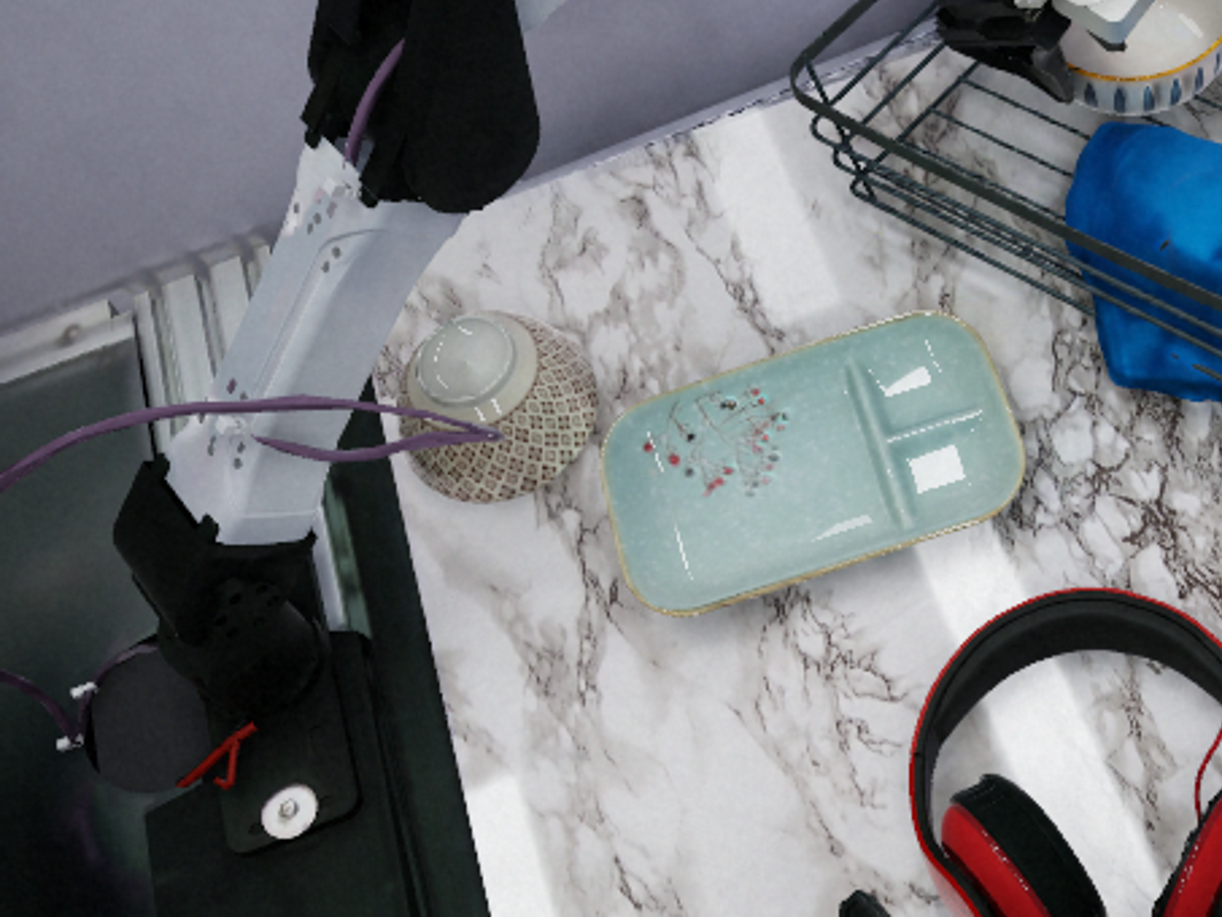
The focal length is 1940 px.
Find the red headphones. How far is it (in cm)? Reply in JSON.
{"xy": [985, 850], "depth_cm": 84.5}
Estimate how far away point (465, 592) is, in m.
1.05
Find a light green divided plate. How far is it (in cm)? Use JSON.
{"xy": [832, 486], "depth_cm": 103.7}
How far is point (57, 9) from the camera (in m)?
1.02
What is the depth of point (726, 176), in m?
1.17
